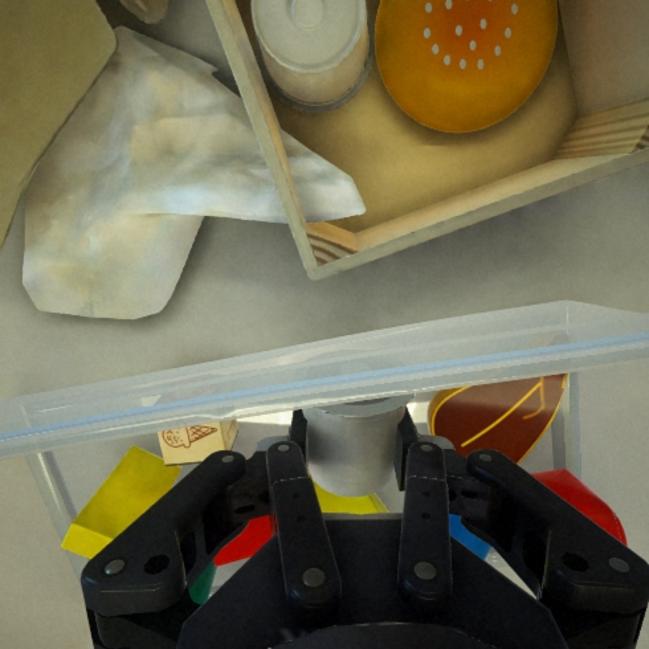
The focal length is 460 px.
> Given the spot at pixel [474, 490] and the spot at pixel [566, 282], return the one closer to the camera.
The spot at pixel [474, 490]
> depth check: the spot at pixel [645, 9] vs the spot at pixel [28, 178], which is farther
The spot at pixel [28, 178]
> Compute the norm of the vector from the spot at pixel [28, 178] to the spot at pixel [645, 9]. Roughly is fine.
22 cm
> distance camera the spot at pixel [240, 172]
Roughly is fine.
18 cm
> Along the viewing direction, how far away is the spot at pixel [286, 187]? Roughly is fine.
15 cm
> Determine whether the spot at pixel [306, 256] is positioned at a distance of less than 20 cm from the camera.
Yes
